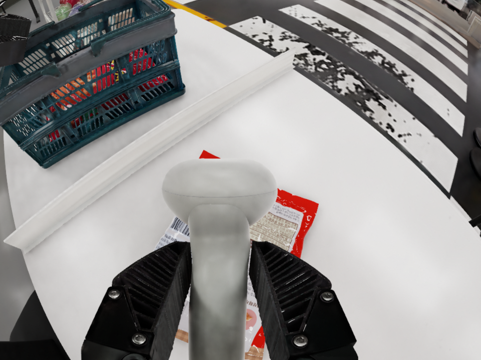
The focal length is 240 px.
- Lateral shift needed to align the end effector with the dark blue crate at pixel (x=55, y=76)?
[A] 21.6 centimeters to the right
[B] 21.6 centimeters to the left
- B
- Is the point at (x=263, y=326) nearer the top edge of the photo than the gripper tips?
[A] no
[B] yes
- A
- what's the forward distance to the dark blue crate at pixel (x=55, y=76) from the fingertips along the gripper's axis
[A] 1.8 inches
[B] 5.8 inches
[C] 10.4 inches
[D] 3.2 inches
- B
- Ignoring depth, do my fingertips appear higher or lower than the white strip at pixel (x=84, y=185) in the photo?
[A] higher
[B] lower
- B
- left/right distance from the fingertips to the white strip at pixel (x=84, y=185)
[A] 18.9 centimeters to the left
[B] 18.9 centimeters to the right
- A
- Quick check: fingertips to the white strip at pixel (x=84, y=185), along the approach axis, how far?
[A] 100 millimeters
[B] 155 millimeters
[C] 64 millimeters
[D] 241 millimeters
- B
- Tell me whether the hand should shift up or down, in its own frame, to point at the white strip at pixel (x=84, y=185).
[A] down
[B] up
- A
